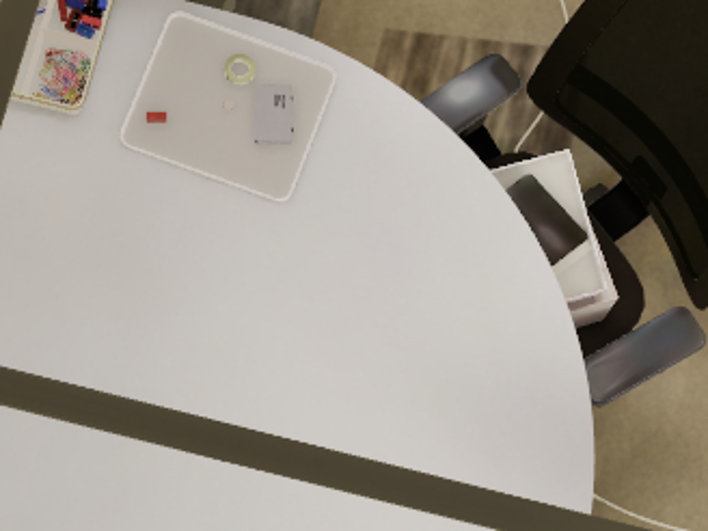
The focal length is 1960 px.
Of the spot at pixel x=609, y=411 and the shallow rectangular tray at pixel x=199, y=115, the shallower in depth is the shallow rectangular tray at pixel x=199, y=115.
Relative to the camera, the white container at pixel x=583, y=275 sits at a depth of 342 cm.
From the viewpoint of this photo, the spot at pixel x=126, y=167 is 323 cm away.
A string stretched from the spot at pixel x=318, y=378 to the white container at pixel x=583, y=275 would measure 56 cm.
